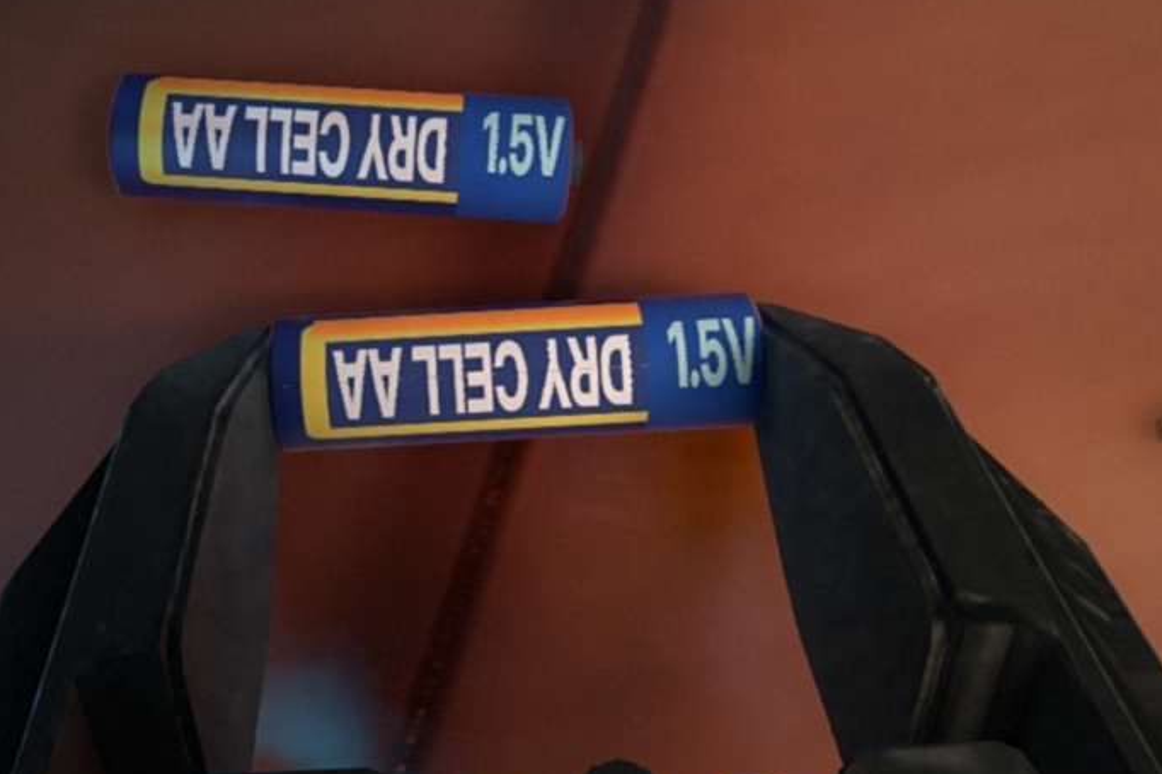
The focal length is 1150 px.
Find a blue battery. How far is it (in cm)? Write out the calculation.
Location: (396, 135)
Opposite edges: (107, 133), (582, 162)
Apparent size = √((582 − 107)² + (162 − 133)²) = 476 px
Actual size ≈ 5.0 cm
Depth = focal length × actual size / apparent size = 1150 × 5.0 / 476 = 12.1 cm
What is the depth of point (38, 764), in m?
0.066
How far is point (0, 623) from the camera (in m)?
0.083
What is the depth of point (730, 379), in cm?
11.1
